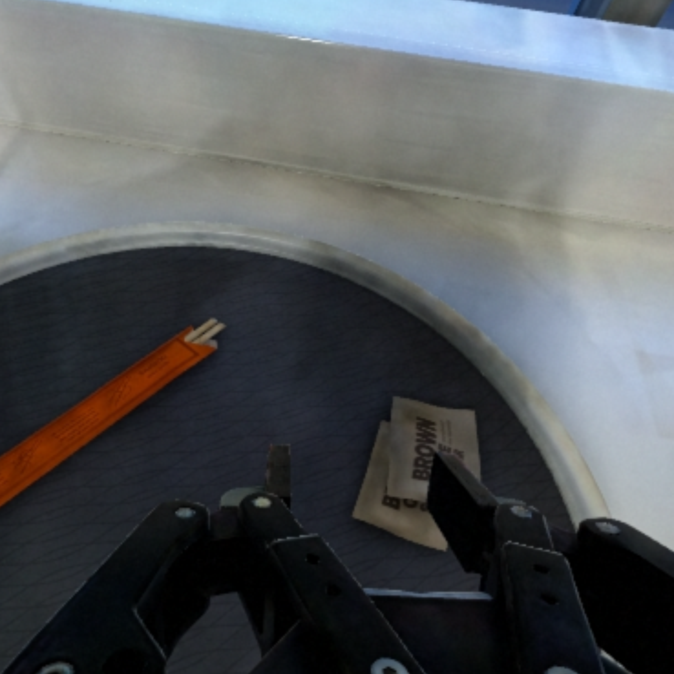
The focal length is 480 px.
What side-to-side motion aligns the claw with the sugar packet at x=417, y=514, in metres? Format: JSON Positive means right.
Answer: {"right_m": 0.044}
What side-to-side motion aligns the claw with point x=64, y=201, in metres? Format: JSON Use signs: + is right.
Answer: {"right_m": -0.202}
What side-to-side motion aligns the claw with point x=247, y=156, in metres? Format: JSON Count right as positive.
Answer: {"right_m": -0.056}
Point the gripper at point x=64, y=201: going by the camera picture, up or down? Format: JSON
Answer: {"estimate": "up"}
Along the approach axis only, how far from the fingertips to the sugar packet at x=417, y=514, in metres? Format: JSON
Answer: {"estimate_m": 0.066}
